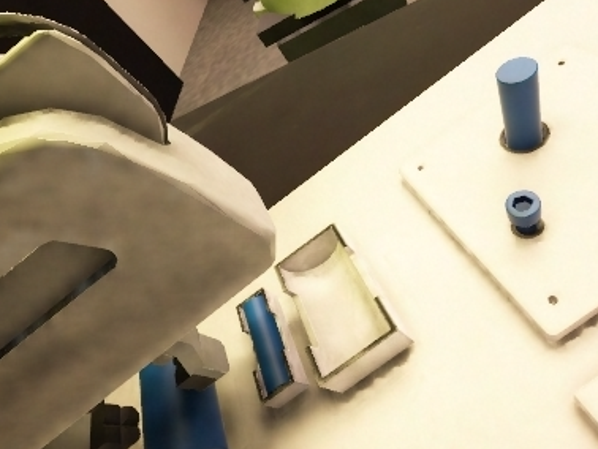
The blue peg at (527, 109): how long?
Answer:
4.3 cm.
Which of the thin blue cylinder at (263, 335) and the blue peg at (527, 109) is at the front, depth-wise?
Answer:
The blue peg.
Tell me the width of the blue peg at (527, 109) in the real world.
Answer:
1.6 cm.
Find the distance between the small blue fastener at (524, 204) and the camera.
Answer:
14.2 cm.
